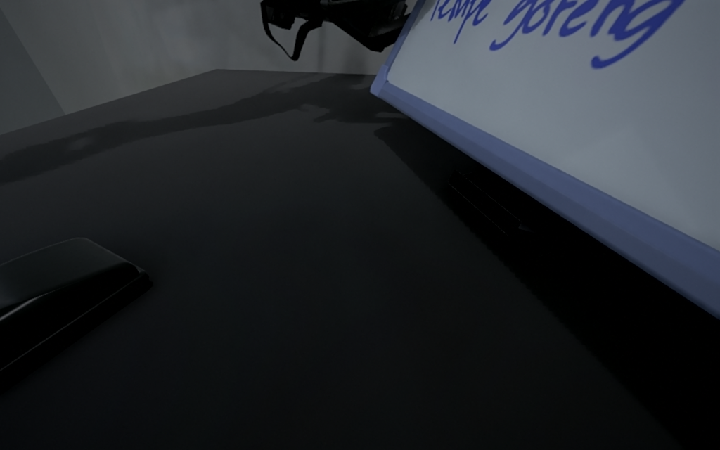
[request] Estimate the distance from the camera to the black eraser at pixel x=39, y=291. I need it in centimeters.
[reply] 14.1 centimetres
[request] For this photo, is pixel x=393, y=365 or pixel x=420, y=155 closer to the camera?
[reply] Pixel x=393, y=365
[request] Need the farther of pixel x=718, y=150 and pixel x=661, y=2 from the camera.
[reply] Pixel x=661, y=2
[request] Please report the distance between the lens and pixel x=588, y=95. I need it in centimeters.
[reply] 11.4 centimetres
